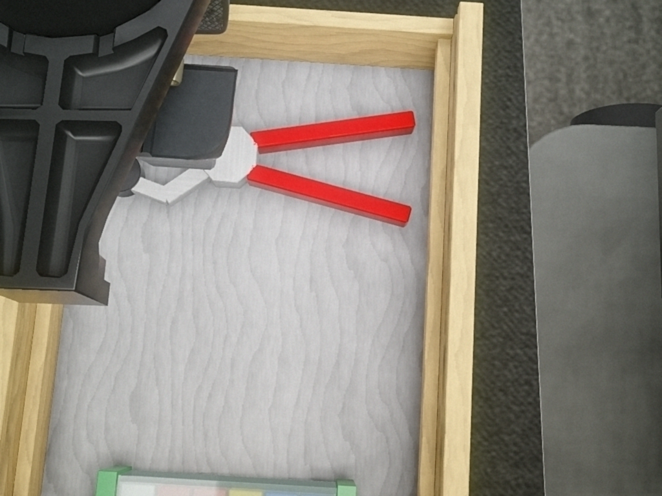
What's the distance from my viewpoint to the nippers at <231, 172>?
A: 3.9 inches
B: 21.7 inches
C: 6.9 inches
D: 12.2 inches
D
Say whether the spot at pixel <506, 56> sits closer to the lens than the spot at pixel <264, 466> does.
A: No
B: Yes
A
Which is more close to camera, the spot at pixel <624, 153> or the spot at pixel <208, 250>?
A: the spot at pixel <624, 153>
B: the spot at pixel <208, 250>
B
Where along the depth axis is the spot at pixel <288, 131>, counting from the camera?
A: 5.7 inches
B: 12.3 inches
B
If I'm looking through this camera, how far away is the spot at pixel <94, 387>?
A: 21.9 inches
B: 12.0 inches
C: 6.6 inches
B
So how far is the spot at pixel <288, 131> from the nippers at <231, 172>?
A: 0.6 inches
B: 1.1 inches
B
